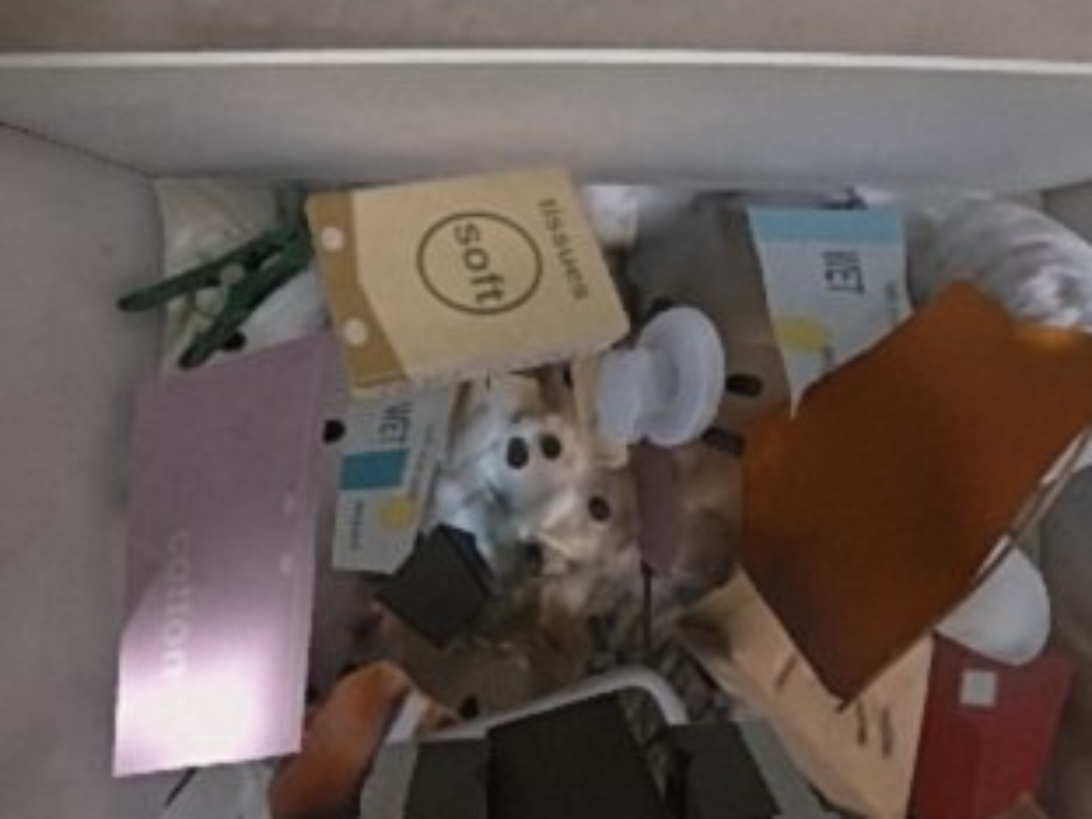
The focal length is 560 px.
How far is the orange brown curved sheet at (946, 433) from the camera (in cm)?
15.6
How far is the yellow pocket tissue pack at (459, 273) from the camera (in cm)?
14.8
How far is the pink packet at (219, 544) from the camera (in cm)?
14.5
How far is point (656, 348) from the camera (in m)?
0.17
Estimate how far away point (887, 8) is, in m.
0.23
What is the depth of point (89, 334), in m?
0.15
